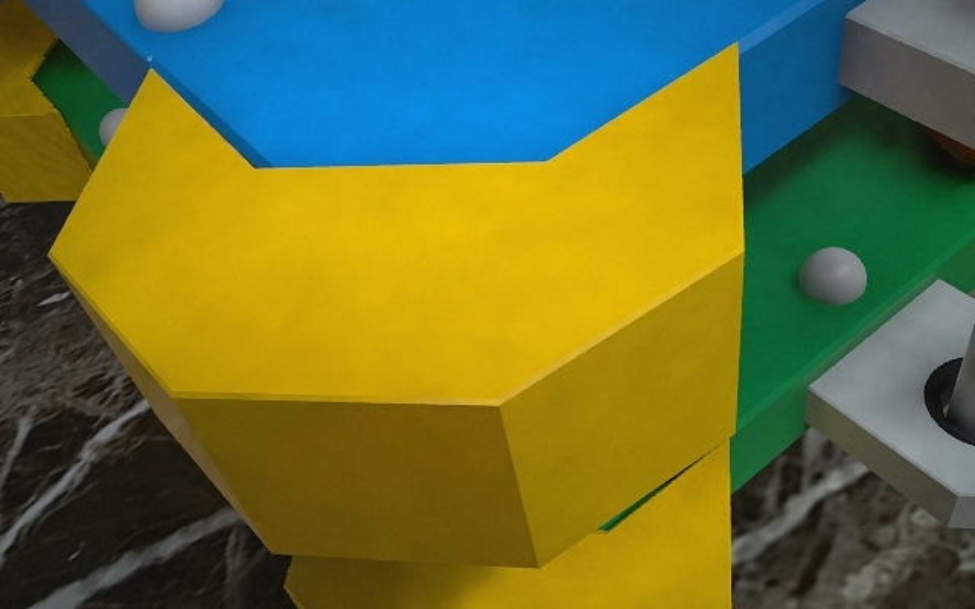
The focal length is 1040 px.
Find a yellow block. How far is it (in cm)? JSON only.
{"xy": [575, 317], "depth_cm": 6.8}
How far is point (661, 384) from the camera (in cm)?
7.4
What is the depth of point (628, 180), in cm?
7.5
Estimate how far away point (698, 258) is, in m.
0.069
